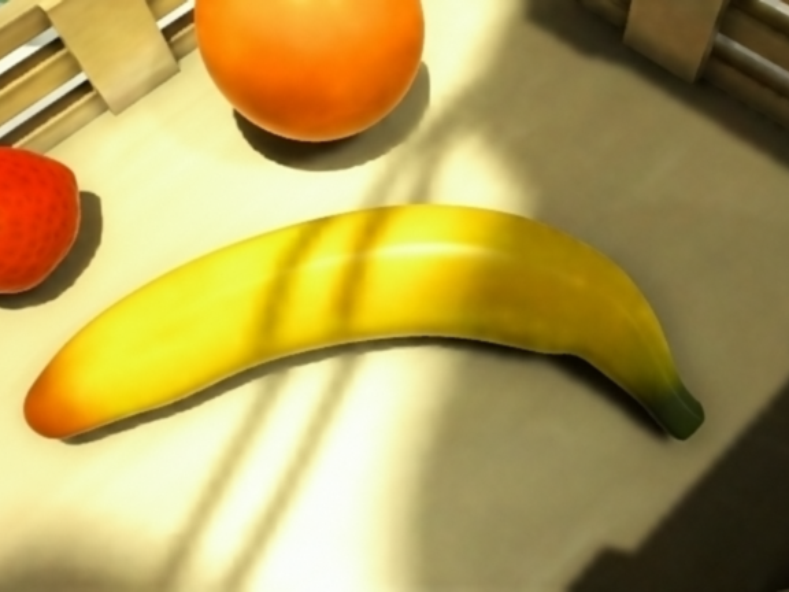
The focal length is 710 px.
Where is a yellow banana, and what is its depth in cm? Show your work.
Position in the image: (537, 300)
Edge pixels: (90, 320), (658, 323)
Size in the image = √((658 - 90)² + (323 - 320)²) = 568 px
Physical size ≈ 15.1 cm
Depth = focal length · physical size / size in the image = 710 · 15.1 / 568 = 18.9 cm
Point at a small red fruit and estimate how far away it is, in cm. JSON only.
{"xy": [23, 221], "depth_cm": 20.6}
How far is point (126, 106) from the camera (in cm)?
26.5
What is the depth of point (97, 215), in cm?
24.5
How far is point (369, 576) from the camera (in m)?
0.183
